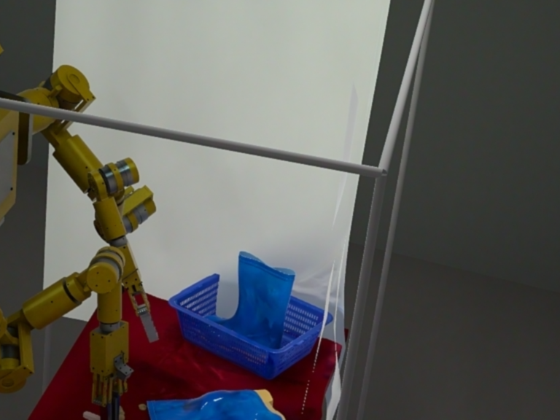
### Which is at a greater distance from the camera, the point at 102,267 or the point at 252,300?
the point at 252,300

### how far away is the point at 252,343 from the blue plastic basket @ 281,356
0.08m

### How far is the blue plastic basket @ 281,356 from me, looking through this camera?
3.26m

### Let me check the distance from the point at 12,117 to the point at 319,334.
0.94m

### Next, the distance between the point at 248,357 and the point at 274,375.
0.08m

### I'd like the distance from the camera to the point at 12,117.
3.02m

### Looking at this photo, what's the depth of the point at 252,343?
3.23m

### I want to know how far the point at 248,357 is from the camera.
3.29m

